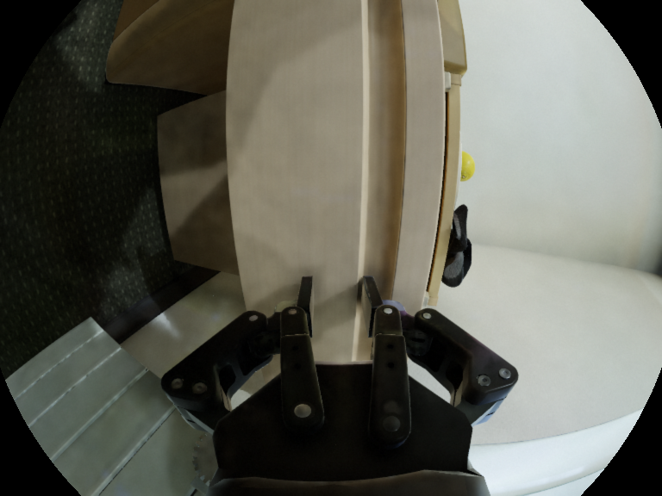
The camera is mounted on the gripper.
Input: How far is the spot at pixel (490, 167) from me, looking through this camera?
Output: 87.8 cm
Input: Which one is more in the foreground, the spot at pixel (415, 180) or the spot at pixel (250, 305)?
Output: The spot at pixel (415, 180)
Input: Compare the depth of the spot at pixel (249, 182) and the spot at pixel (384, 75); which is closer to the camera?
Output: The spot at pixel (384, 75)
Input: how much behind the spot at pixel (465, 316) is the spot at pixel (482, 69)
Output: 20.4 cm
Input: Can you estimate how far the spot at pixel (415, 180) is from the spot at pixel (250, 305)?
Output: 15.6 cm
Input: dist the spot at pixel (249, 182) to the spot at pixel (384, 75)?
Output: 10.7 cm
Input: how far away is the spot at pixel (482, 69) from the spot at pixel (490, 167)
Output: 46.5 cm
